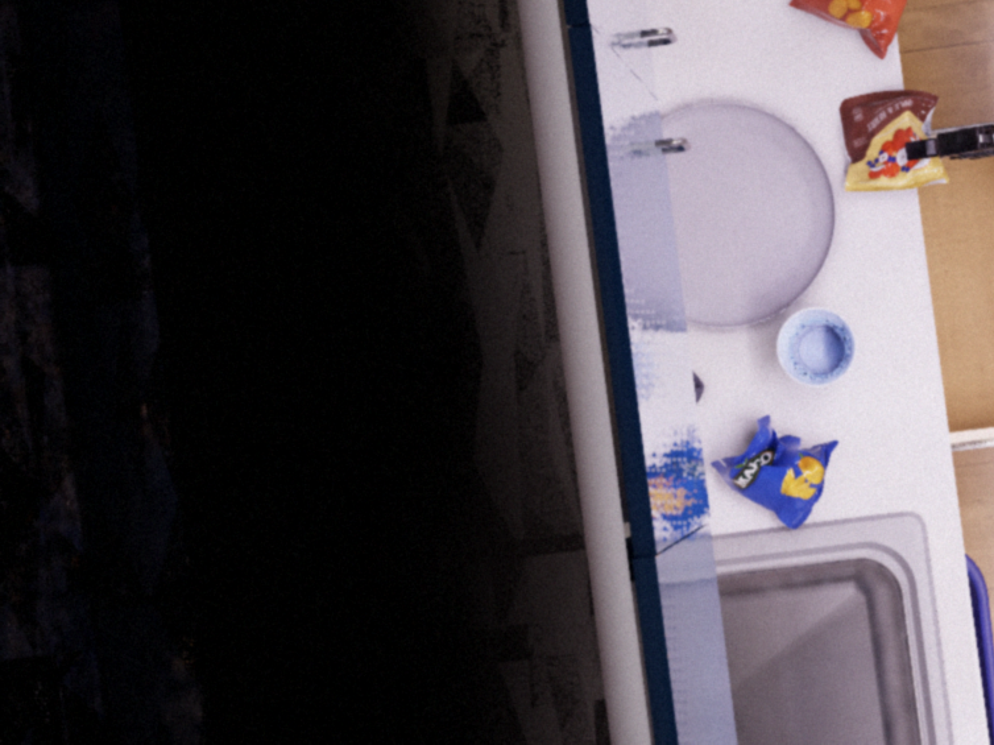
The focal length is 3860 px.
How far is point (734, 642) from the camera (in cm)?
464.3
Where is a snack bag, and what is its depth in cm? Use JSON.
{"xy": [903, 119], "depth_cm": 446.4}
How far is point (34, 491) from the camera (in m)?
2.79
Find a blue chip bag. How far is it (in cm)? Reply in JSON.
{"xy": [773, 471], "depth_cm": 444.5}
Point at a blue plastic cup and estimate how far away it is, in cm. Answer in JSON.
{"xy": [828, 343], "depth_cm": 450.9}
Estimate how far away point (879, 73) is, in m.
4.51
